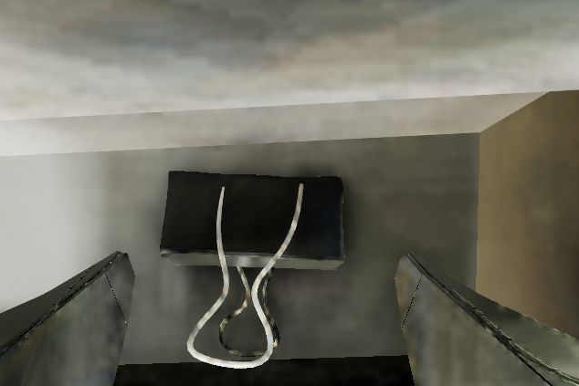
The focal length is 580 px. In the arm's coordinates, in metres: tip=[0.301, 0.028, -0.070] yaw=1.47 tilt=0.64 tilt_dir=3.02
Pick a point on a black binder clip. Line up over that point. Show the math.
Black binder clip: at (194, 221)
Where the gripper would land: (262, 228)
Offset right in the picture ~ -0.018 m
Offset up in the picture ~ 0.001 m
Picture right, in the arm's axes = (cos(yaw), sin(yaw)) = (cos(1.47), sin(1.47)) = (0.101, 0.995)
Picture up, in the arm's axes = (-sin(yaw), cos(yaw)) = (-0.995, 0.101)
Move = offset right * picture right + offset up * picture up = -0.018 * (0.101, 0.995) + 0.001 * (-0.995, 0.101) = (-0.003, -0.018) m
Target = tip + move = (0.301, 0.028) + (-0.003, -0.018) = (0.298, 0.010) m
Length of the move = sqrt((-0.003)**2 + (-0.018)**2) = 0.018 m
Already lined up (within 0.02 m)? 0.018 < 0.02, so yes
